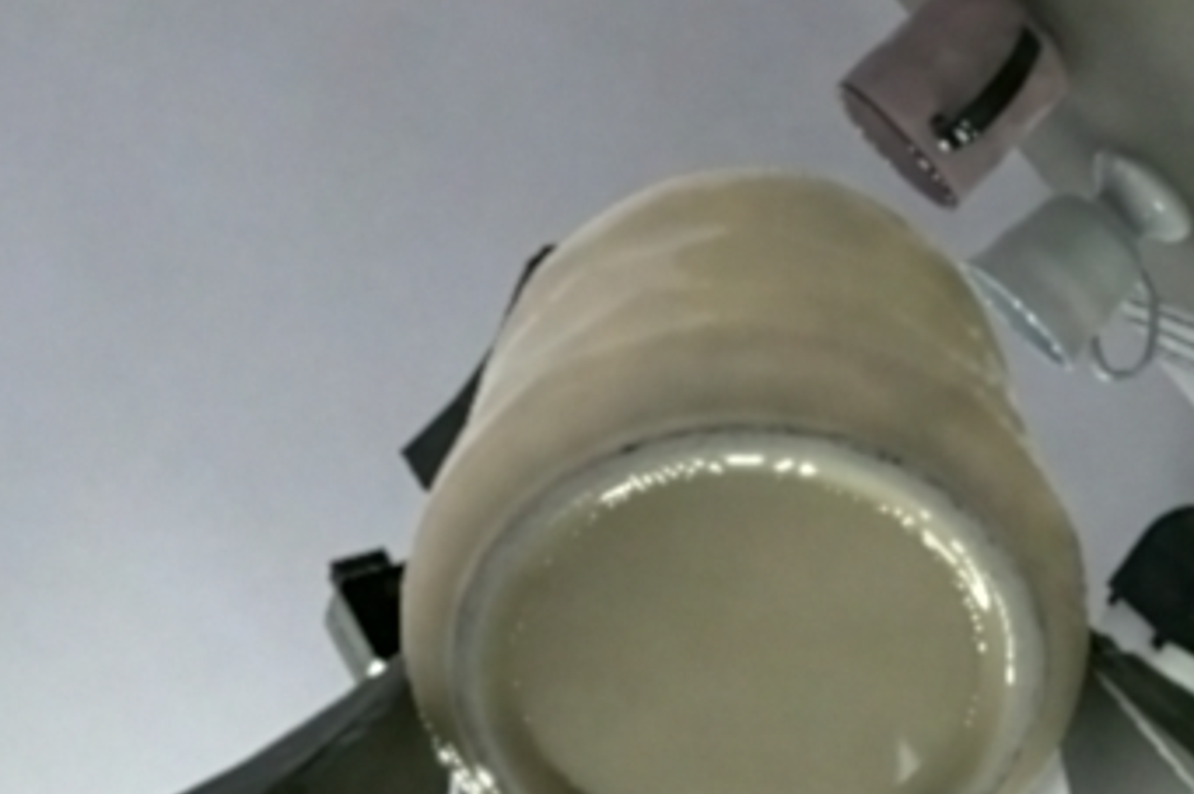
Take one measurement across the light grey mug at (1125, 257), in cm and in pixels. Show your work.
Real size ≈ 11.2 cm
Edges: (1024, 338), (1186, 209)
Size in pixels = sqrt((1186 - 1024)^2 + (338 - 209)^2) = 207 px
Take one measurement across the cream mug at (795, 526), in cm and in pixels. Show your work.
Real size ≈ 7.6 cm
Edges: (413, 686), (1028, 430)
Size in pixels = sqrt((1028 - 413)^2 + (686 - 430)^2) = 666 px
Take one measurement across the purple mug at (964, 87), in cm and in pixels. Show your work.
Real size ≈ 8.1 cm
Edges: (900, 23), (1018, 141)
Size in pixels = sqrt((1018 - 900)^2 + (141 - 23)^2) = 167 px
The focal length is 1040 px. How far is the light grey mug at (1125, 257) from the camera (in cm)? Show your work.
Distance = focal length * real size / size in pixels = 1040 * 11.2 / 207 = 56.3 cm
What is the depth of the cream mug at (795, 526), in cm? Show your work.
Distance = focal length * real size / size in pixels = 1040 * 7.6 / 666 = 11.9 cm
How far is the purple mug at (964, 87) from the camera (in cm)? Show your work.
Distance = focal length * real size / size in pixels = 1040 * 8.1 / 167 = 50.4 cm
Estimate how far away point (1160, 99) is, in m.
0.463
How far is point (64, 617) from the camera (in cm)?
79.1
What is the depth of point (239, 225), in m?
0.708
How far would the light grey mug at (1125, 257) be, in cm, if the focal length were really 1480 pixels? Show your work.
Distance = focal length * real size / size in pixels = 1480 * 11.2 / 207 = 80.1 cm
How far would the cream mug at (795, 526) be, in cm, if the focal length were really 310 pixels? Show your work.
Distance = focal length * real size / size in pixels = 310 * 7.6 / 666 = 3.5 cm
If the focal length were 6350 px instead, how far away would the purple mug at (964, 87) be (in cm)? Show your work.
Distance = focal length * real size / size in pixels = 6350 * 8.1 / 167 = 308.0 cm
